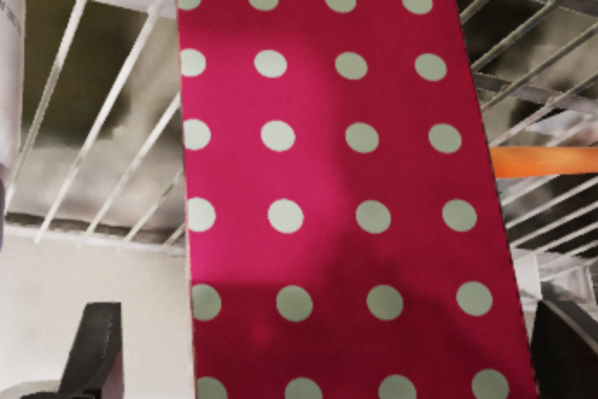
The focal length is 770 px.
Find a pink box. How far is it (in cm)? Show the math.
Pixel: (408, 287)
Endpoints: (183, 177), (492, 165)
Size in the image = √((492 - 183)² + (177 - 165)²) = 309 px
Real size ≈ 6.7 cm
Depth = focal length × real size / size in the image = 770 × 6.7 / 309 = 16.7 cm
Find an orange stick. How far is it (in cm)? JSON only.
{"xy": [595, 161], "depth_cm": 35.4}
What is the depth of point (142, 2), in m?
0.262
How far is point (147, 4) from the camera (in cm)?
26.3
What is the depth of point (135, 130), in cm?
55.4
